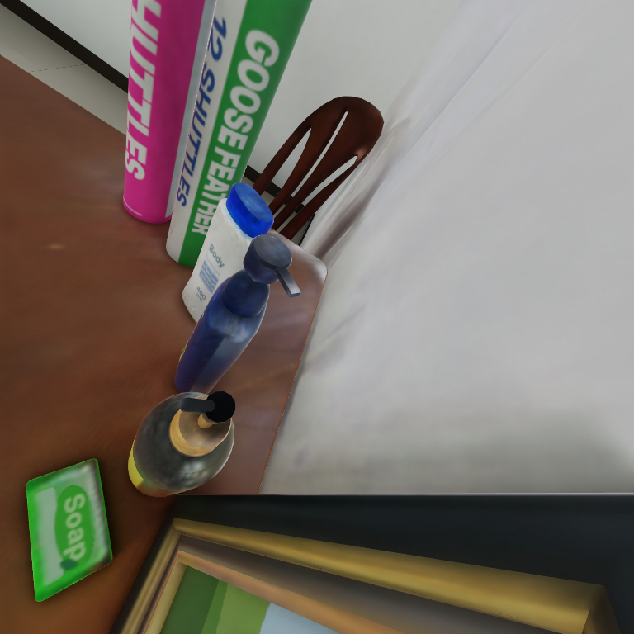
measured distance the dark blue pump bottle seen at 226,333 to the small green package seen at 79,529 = 200 mm
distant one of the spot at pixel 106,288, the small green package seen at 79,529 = The spot at pixel 106,288
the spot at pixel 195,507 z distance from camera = 232 mm
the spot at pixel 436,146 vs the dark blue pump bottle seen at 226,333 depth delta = 227 mm
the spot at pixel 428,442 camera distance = 168 mm
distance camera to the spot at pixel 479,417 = 148 mm
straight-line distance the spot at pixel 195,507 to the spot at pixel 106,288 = 280 mm
